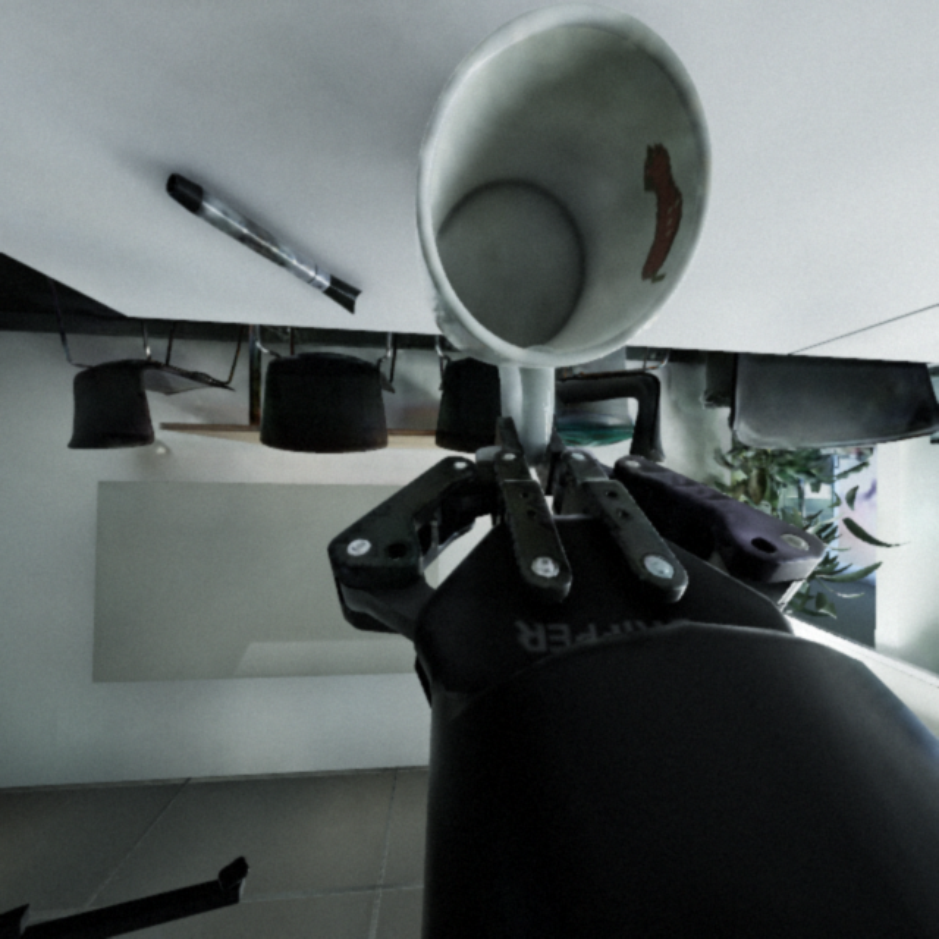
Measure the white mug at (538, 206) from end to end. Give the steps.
Actual size ≈ 8.5 cm
Opposite edges: (429, 118), (664, 308)
Size in the image = sqrt((664 - 429)^2 + (308 - 118)^2) = 302 px
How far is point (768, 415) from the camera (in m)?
0.77
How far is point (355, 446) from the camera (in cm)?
127.8
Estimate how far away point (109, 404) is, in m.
1.37
